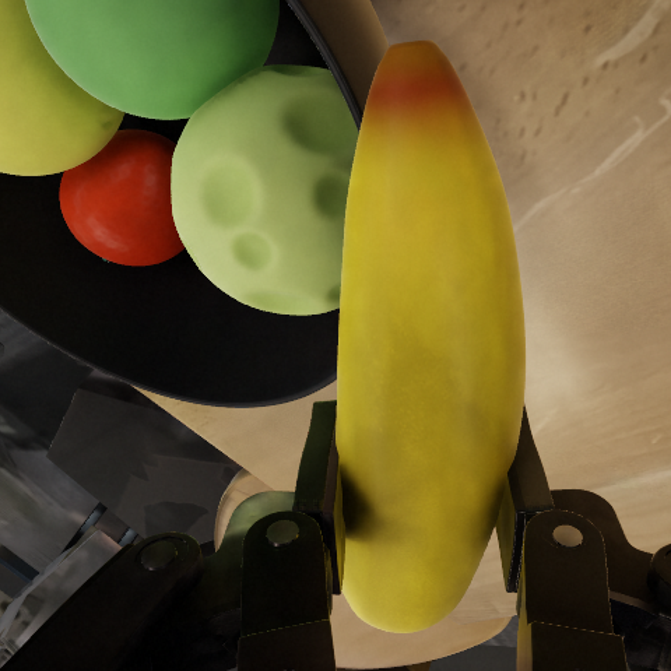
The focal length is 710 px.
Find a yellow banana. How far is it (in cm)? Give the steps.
Pixel: (411, 469)
Endpoints: (338, 335), (525, 339)
Size in the image = sqrt((525 - 338)^2 + (339 - 335)^2) = 187 px
True size: about 3.2 cm
Depth = focal length * true size / size in the image = 710 * 3.2 / 187 = 12.1 cm
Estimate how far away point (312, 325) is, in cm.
23.0
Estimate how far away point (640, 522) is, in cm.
30.5
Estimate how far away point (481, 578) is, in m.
0.388
